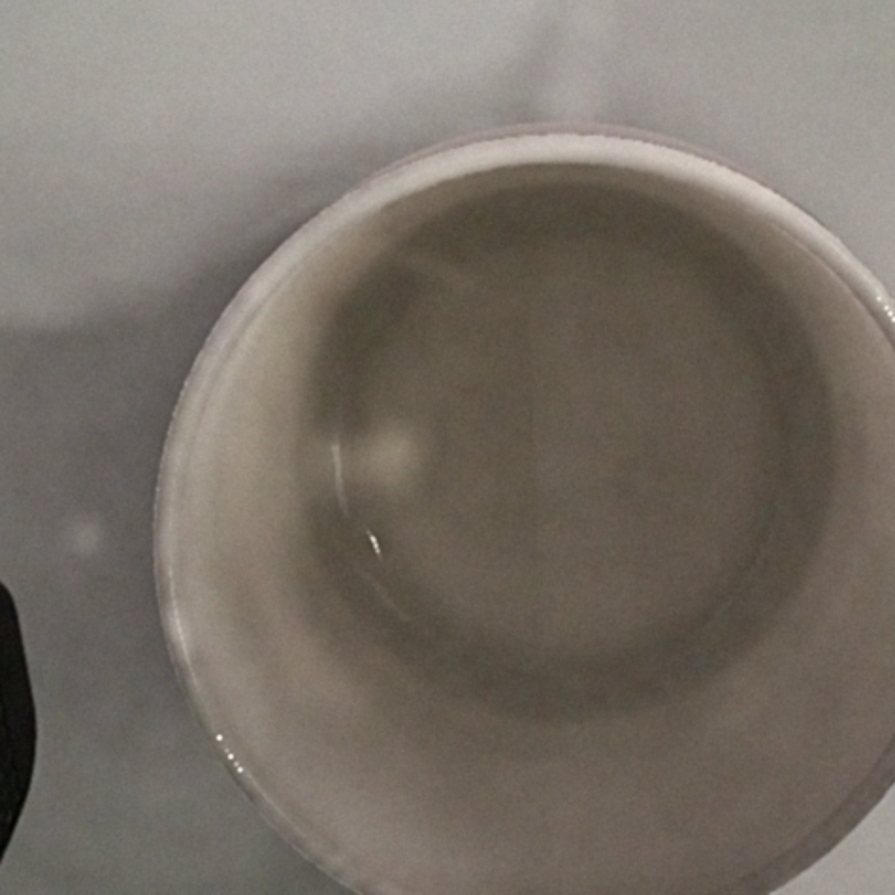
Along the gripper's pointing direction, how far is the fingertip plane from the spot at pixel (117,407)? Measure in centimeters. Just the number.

9.6

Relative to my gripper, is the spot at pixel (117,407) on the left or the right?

left

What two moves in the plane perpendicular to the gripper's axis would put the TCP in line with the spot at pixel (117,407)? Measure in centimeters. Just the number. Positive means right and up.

-7.4, -2.2

